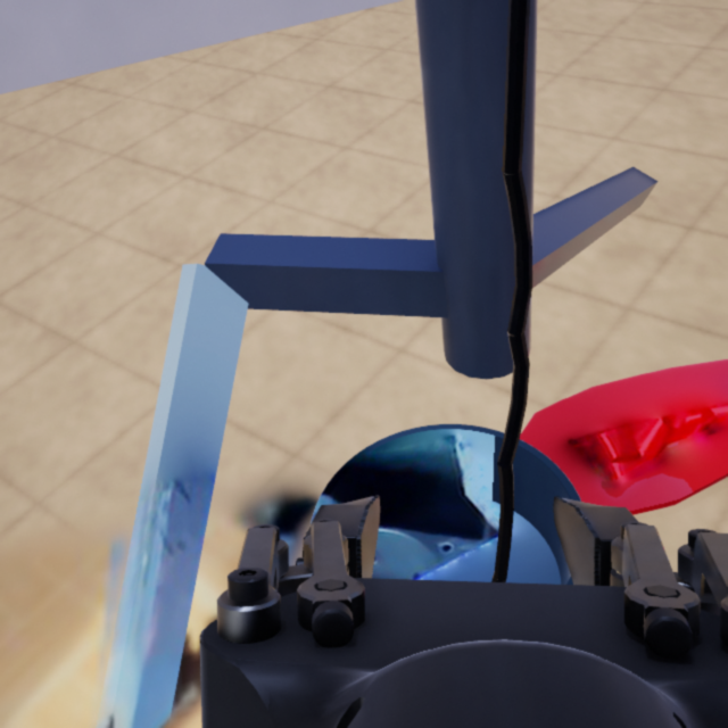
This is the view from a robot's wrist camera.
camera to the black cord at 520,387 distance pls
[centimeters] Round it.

~28 centimetres

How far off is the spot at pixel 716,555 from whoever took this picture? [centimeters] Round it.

~14 centimetres

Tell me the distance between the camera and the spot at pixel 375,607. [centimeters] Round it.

~13 centimetres

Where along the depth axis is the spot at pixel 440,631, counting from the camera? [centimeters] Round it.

~12 centimetres

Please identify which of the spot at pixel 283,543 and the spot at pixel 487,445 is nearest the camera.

the spot at pixel 283,543

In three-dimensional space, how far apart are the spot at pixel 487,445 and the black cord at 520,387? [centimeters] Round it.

~66 centimetres

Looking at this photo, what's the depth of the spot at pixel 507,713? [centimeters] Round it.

~8 centimetres

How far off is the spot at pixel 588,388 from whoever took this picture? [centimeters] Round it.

~124 centimetres

